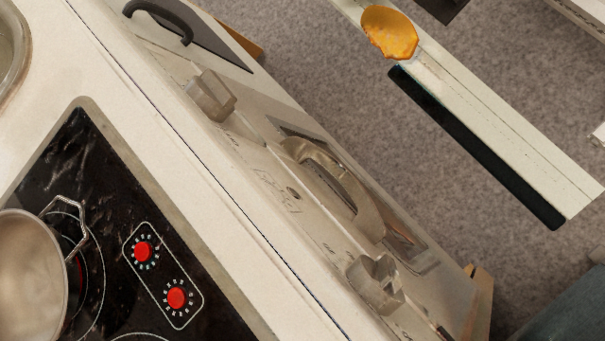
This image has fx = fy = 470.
### I want to know how far the spot at pixel 77,78 is from the spot at pixel 579,192. (in mm) Answer in JSON.
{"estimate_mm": 318}

### Roughly how much farther back than the spot at pixel 52,107 is the spot at pixel 329,85 in mm? Answer in JSON.
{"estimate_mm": 606}

### How much larger is the depth of the spot at pixel 77,78 than that of the spot at pixel 579,192 in mm? Answer in JSON.
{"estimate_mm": 126}

